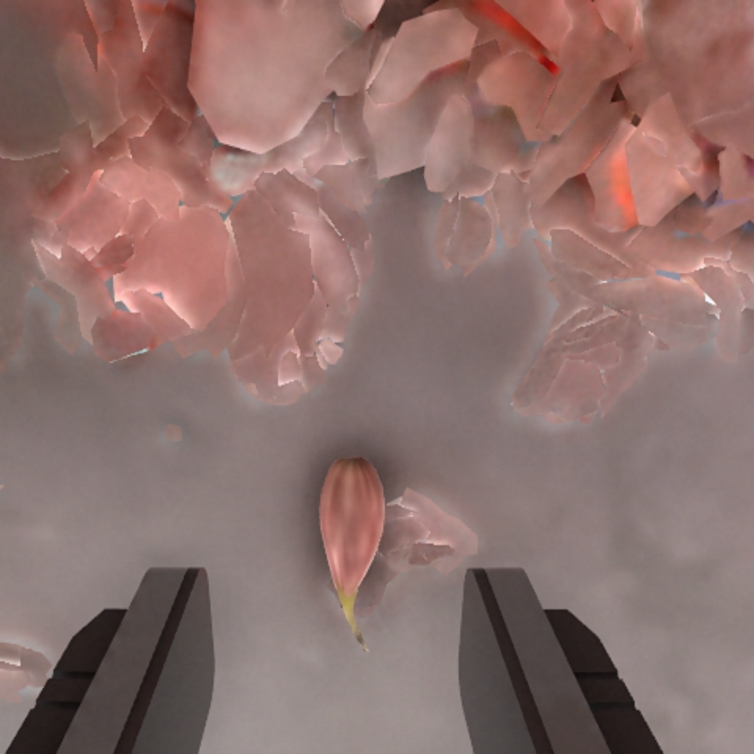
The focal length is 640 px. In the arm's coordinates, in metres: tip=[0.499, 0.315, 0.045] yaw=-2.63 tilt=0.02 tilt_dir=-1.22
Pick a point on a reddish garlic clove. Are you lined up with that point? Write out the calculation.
Reddish garlic clove: pixel (349, 508)
Where the gripper would land: (336, 521)
Error right in the picture ~ 0.003 m
Error up in the picture ~ 0.003 m
Picture right, in the arm's axes = (cos(yaw), sin(yaw)) = (cos(-2.63), sin(-2.63)) = (-0.872, -0.490)
Picture up, in the arm's axes = (-sin(yaw), cos(yaw)) = (0.490, -0.872)
Move = error right * picture right + error up * picture up = 0.003 * (-0.872, -0.490) + 0.003 * (0.490, -0.872) = (-0.001, -0.004) m
Goal = tip + move = (0.499, 0.315) + (-0.001, -0.004) = (0.498, 0.311) m
Length of the move = sqrt((-0.001)**2 + (-0.004)**2) = 0.004 m
Lined up (within 0.02 m)? 0.004 < 0.02, so yes
